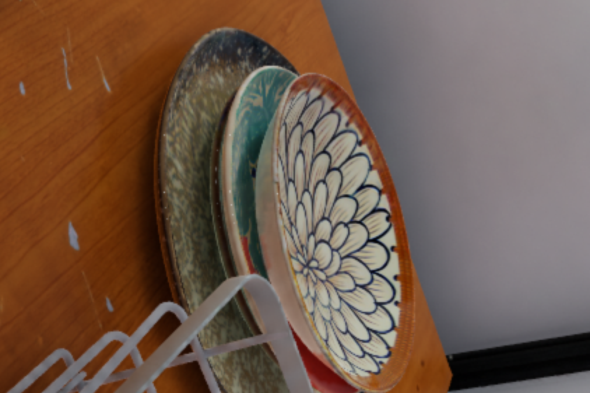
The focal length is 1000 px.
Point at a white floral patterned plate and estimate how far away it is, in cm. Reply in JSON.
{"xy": [362, 329], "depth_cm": 67.6}
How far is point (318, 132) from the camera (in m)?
0.66
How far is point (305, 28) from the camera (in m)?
0.78
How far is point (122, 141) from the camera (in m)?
0.52
